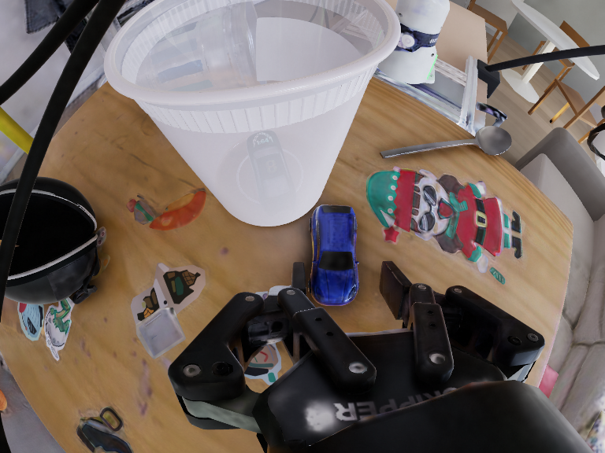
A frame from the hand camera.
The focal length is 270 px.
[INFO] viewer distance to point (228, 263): 182 mm
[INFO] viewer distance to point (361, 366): 66 mm
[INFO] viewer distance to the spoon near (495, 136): 225 mm
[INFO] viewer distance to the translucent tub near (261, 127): 76 mm
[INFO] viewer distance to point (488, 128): 227 mm
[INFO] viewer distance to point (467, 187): 210 mm
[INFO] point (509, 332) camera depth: 77 mm
